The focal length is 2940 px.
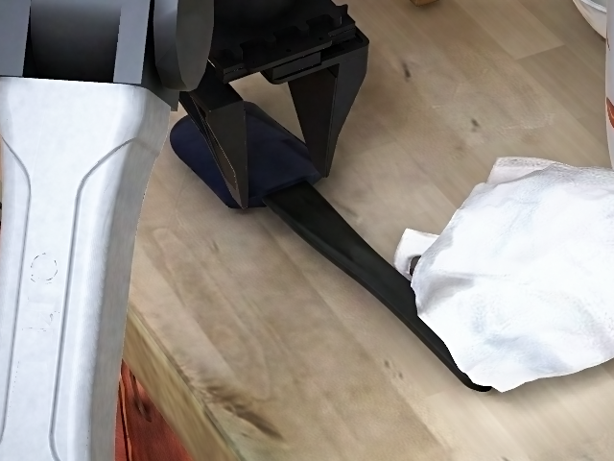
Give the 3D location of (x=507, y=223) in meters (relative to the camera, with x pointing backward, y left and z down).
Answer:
(-1.542, -0.105, -0.004)

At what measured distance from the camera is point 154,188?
166.1cm

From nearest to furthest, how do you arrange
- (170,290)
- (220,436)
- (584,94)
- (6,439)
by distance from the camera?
1. (6,439)
2. (220,436)
3. (170,290)
4. (584,94)

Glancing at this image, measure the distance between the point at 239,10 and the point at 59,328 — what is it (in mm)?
360

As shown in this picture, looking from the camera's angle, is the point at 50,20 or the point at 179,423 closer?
the point at 50,20

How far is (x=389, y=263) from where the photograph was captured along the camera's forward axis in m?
1.59

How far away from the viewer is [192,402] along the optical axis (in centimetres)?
151.3

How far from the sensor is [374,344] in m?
1.53

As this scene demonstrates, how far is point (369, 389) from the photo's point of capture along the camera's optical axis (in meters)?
1.50

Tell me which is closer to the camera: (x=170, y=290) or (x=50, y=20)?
(x=50, y=20)

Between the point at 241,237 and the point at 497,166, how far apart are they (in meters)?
0.15

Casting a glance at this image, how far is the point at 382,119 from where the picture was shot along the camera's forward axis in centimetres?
170.5

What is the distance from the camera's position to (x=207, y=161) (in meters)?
1.66

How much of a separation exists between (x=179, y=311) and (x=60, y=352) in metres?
0.37

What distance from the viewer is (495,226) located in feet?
5.06

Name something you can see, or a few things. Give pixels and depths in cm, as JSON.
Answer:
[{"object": "navy blue spatula", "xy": [276, 172], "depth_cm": 164.1}, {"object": "small white cloth", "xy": [561, 297], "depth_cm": 150.3}]

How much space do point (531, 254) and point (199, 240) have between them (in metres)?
0.20

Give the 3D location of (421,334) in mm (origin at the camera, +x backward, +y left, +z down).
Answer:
(-1519, -59, 54)
